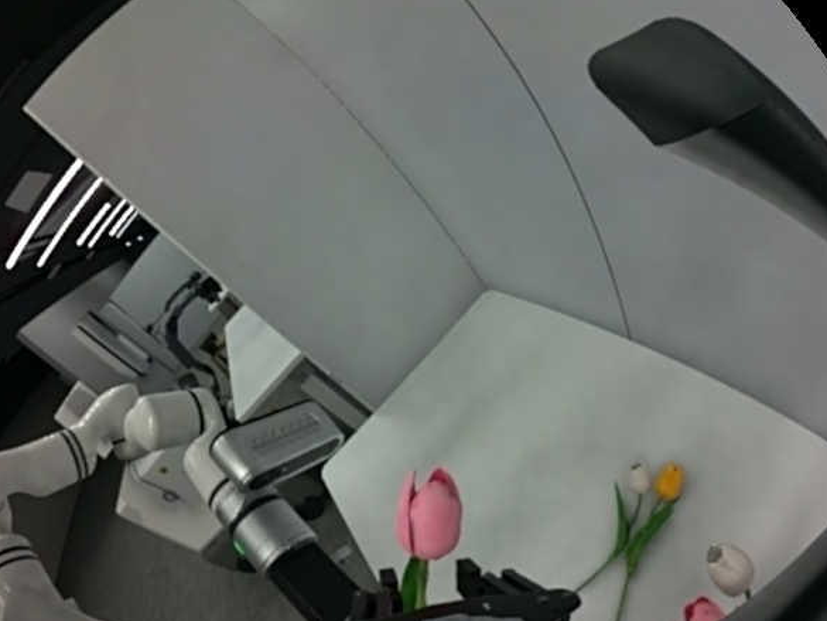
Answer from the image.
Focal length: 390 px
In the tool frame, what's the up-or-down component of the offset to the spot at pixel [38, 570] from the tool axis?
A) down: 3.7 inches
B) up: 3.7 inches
A) down: 3.7 inches
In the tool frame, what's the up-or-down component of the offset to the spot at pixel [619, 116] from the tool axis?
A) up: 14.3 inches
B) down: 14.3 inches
A) up: 14.3 inches
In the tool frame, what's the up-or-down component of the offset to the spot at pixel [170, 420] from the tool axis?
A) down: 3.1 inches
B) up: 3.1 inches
B) up: 3.1 inches
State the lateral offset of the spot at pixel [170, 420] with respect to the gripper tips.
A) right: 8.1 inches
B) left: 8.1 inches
B) left: 8.1 inches
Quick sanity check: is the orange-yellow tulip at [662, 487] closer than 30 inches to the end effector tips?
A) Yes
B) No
A) Yes
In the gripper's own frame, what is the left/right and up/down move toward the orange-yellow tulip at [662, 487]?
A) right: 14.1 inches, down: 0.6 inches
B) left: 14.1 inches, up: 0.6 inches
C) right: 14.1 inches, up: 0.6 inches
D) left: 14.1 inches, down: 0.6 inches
A) right: 14.1 inches, down: 0.6 inches
